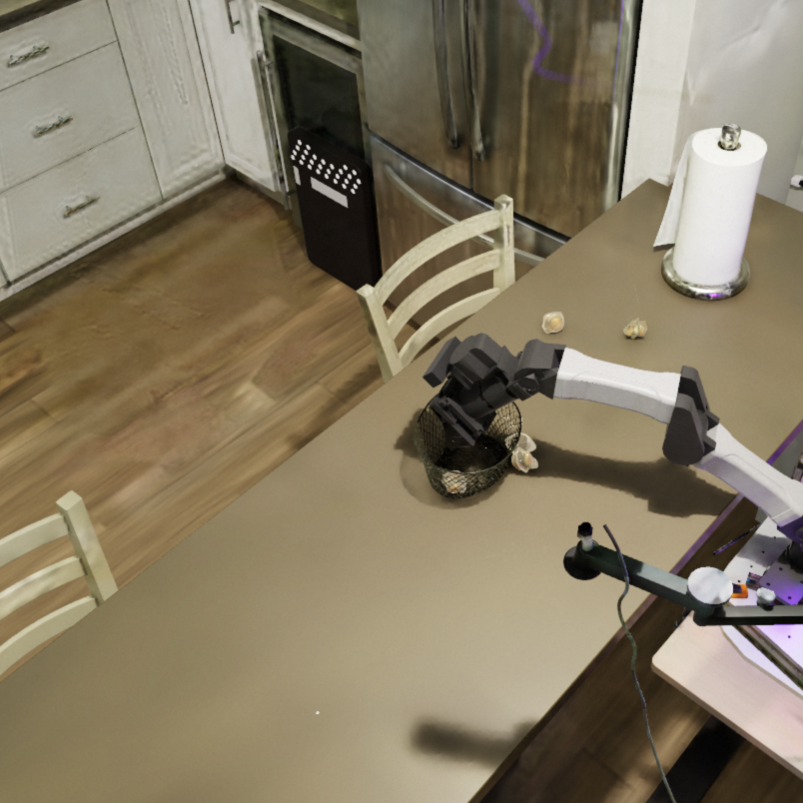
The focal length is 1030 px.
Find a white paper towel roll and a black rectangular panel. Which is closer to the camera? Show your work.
White paper towel roll: pixel (716, 230), depth ~ 197.0 cm
Black rectangular panel: pixel (349, 202), depth ~ 322.4 cm
Compare the depths: 197.0 < 322.4
Closer: white paper towel roll
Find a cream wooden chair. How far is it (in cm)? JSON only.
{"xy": [412, 304], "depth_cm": 221.8}
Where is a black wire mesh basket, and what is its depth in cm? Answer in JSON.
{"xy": [496, 473], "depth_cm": 176.7}
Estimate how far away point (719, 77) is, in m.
2.276
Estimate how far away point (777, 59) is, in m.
2.463
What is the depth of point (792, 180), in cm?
291.3
